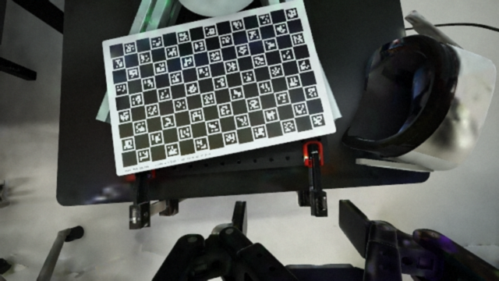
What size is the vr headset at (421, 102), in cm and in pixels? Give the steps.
True size ≈ 18.5 cm
Opposite edges: (399, 169), (445, 34)
Apparent size = sqrt((445 - 399)^2 + (169 - 34)^2) = 143 px
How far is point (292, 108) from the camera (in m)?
0.271
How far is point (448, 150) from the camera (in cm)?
23.2
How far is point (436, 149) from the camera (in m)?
0.234
